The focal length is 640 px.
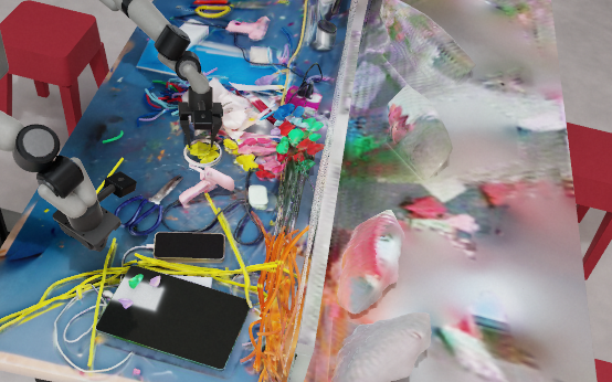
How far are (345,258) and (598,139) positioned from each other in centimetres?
152.3

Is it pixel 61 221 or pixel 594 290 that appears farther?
pixel 594 290

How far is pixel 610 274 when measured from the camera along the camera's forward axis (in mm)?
2645

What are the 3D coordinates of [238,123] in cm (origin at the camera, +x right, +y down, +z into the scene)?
(-16.4, -16.3, 156.2)

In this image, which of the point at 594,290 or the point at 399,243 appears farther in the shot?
the point at 594,290

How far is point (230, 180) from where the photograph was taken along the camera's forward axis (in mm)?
1452

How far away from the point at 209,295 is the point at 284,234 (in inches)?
8.44

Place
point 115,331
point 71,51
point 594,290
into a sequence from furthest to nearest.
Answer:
1. point 594,290
2. point 71,51
3. point 115,331

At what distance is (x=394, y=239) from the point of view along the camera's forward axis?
4.499 ft

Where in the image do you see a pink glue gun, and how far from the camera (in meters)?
[256, 29], 1.935 meters

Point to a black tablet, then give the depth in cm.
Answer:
(168,316), 123.0 cm

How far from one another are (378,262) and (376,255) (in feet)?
0.056

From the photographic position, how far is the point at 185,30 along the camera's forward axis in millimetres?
1867

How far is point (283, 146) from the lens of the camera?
1544 millimetres

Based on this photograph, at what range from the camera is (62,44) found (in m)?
2.371

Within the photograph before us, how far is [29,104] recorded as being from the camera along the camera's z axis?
2.835m

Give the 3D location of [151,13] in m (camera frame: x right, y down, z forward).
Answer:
(-0.345, -0.396, 1.453)

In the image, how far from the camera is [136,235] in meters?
1.370

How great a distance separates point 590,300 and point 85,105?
228.1 centimetres
